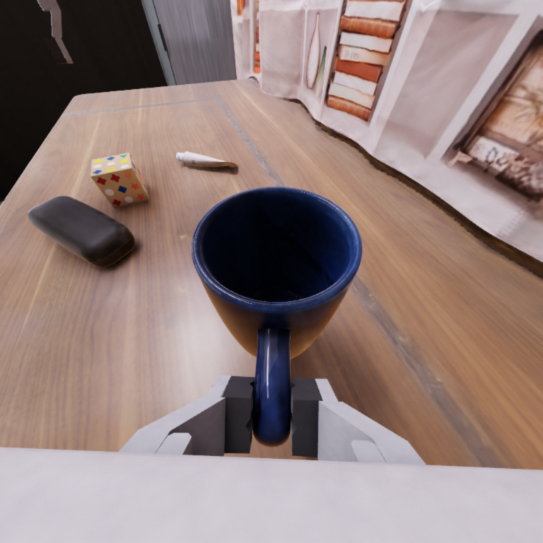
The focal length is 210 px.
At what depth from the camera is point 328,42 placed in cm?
45.1

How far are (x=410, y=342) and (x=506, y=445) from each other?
92mm

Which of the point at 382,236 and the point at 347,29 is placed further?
the point at 347,29

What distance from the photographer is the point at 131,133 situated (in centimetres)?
53.1

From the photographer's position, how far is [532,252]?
9.85 inches

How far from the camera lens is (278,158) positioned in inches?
17.65

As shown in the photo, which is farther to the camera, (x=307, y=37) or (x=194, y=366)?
(x=307, y=37)

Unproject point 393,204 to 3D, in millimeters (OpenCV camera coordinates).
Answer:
(205, -112, 349)

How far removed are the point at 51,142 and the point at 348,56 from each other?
0.700 meters

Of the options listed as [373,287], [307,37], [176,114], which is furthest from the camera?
[176,114]

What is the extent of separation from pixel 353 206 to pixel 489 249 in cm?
19.2

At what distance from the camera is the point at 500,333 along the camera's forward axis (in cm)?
21.8

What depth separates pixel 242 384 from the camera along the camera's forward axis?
2.92 inches

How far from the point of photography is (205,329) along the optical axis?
0.728ft

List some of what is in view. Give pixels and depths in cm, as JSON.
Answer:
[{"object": "black glasses case", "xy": [95, 231], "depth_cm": 25.8}, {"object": "patterned toy cube", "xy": [119, 191], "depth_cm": 33.1}, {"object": "dark blue cup", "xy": [284, 243], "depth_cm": 15.5}, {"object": "white toothpaste tube", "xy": [196, 161], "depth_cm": 40.8}]

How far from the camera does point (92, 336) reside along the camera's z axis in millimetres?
218

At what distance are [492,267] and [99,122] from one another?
36.14 inches

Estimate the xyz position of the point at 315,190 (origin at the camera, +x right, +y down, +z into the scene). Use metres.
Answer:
(0.080, -0.146, 0.375)
